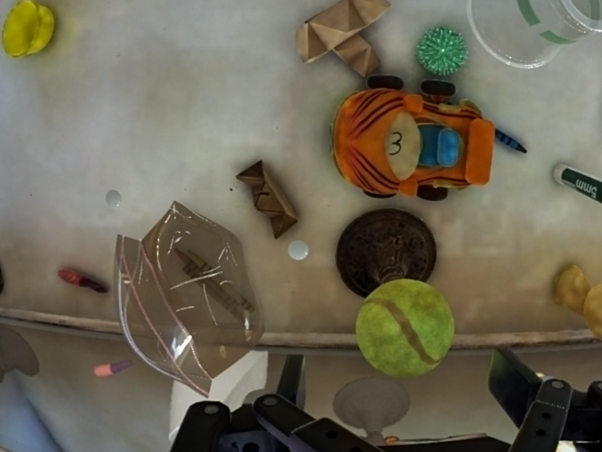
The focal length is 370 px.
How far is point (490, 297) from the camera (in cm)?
35.9
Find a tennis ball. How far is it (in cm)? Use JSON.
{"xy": [395, 318], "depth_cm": 20.6}
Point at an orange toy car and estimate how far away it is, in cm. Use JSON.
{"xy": [383, 123], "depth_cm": 22.9}
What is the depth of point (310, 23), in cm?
21.0
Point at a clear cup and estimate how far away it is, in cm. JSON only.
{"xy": [522, 25], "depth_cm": 19.4}
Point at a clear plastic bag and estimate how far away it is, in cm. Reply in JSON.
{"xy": [216, 318], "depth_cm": 29.1}
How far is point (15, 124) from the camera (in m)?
0.264
